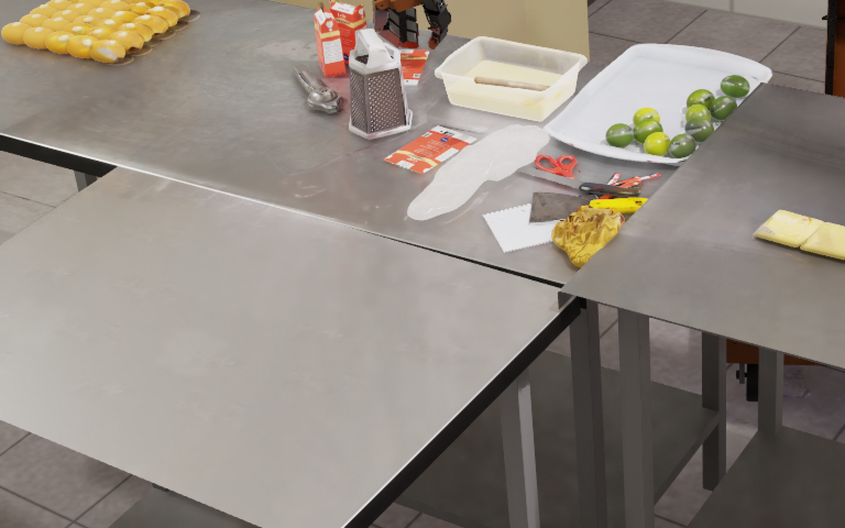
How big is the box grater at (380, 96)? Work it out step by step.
Real size ≈ 19.7 cm
Endpoints: (380, 39), (380, 137)
Size in the image = 137 - 39 = 98 px
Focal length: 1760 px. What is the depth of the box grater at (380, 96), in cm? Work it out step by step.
Depth = focal length * real size / size in the image = 1760 * 19.7 / 98 = 353.8 cm
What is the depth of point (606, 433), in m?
3.767
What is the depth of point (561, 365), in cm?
398.9
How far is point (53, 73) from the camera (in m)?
3.864
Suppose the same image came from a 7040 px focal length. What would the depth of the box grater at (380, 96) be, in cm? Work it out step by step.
Depth = focal length * real size / size in the image = 7040 * 19.7 / 98 = 1415.2 cm
